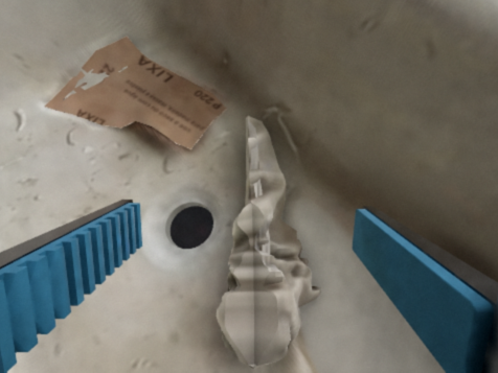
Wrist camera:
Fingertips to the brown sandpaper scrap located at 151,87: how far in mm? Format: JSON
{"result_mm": 202}
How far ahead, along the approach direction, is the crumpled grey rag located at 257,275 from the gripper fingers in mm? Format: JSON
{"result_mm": 36}
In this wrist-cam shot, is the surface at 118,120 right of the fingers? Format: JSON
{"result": false}
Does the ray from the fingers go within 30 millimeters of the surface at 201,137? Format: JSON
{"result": false}
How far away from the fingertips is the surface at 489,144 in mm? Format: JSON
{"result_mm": 118}
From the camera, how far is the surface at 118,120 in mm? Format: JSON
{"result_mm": 212}
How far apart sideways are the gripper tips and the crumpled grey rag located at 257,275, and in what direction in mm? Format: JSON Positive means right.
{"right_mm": 3}
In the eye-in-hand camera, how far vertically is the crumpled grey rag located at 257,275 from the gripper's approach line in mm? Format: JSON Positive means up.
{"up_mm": -43}
